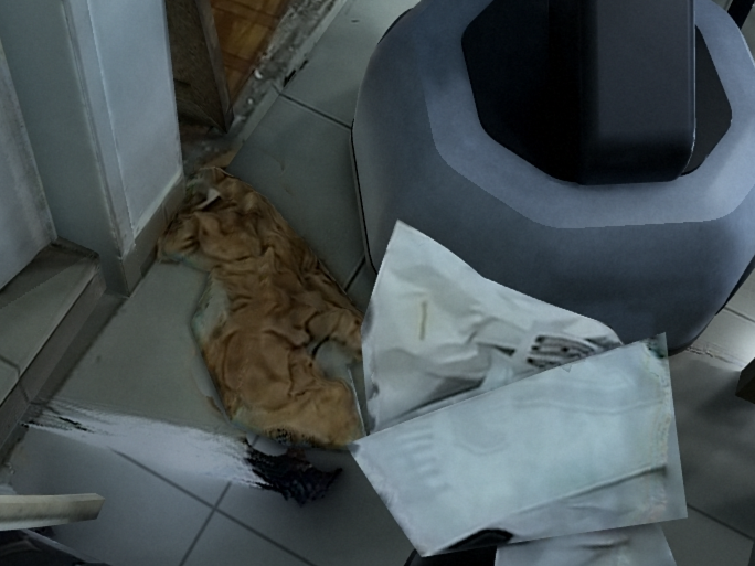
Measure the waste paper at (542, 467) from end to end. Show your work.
Physical span ≈ 24.8 cm
Endpoints: (393, 515), (675, 425)
Apparent span = √((675 - 393)² + (515 - 425)²) = 296 px
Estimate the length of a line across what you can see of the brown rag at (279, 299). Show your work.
Physical span ≈ 20.7 cm
Endpoints: (193, 335), (333, 278)
Apparent span = √((333 - 193)² + (335 - 278)²) = 151 px
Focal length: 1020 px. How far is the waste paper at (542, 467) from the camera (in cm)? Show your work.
Distance = focal length · physical span / apparent span = 1020 · 24.8 / 296 = 85.5 cm
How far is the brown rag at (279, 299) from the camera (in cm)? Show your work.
Distance = focal length · physical span / apparent span = 1020 · 20.7 / 151 = 139.8 cm
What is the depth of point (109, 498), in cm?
124.2
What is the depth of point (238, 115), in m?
1.532
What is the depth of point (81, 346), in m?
1.340
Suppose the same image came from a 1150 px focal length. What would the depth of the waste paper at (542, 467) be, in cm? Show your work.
Distance = focal length · physical span / apparent span = 1150 · 24.8 / 296 = 96.4 cm
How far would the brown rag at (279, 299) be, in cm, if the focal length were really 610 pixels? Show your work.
Distance = focal length · physical span / apparent span = 610 · 20.7 / 151 = 83.6 cm
